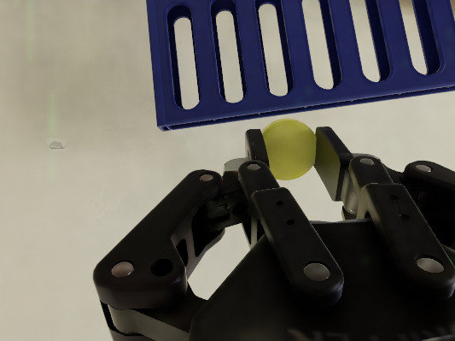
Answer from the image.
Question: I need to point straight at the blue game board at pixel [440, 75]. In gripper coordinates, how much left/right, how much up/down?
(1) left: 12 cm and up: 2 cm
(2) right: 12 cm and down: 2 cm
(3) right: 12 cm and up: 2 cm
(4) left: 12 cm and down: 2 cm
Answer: (3)

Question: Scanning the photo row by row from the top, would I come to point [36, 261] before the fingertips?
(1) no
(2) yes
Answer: (1)

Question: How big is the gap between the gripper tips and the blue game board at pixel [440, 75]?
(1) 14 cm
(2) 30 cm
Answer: (1)

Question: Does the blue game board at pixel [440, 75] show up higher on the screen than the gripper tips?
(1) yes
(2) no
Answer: (1)

